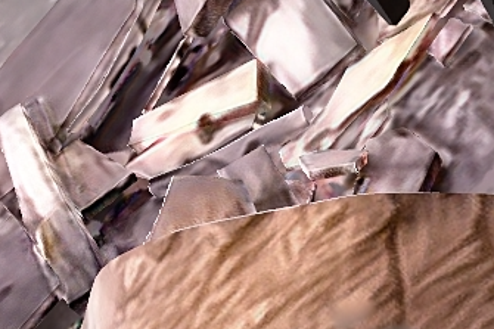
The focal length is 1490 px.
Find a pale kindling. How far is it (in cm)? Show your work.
Pixel: (53, 235)
Edges: (23, 222), (69, 199)
Size in the image = √((69 − 23)² + (222 − 199)²) = 51 px
Real size ≈ 2.6 cm
Distance from the camera = focal length × real size / size in the image = 1490 × 2.6 / 51 = 76.0 cm
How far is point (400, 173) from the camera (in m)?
0.64
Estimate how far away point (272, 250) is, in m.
0.43
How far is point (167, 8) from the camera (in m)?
0.85
